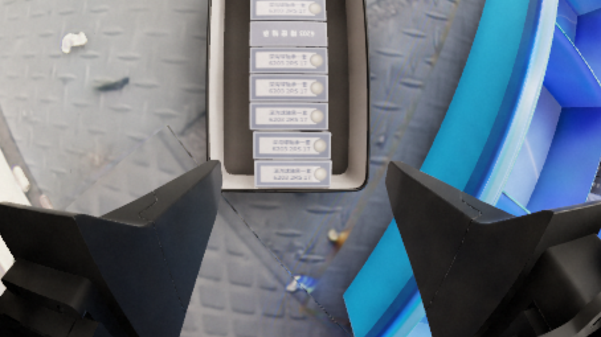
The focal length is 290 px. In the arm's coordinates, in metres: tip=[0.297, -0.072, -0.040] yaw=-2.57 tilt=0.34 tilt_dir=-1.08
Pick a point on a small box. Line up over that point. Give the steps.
Small box: at (279, 142)
Going straight down, the gripper lands at: (295, 155)
Error right in the image ≈ -0.009 m
Error up in the image ≈ 0.008 m
Image right, in the arm's axes = (cos(yaw), sin(yaw)) = (cos(-2.57), sin(-2.57)) = (-0.841, -0.541)
Image up, in the arm's axes = (-sin(yaw), cos(yaw)) = (0.541, -0.841)
Move = error right * image right + error up * image up = -0.009 * (-0.841, -0.541) + 0.008 * (0.541, -0.841) = (0.012, -0.002) m
Target = tip + move = (0.297, -0.072) + (0.012, -0.002) = (0.309, -0.074) m
Distance to move = sqrt(0.012^2 + (-0.002)^2) = 0.012 m
Already lined up (within 0.02 m)? 0.012 < 0.02, so yes
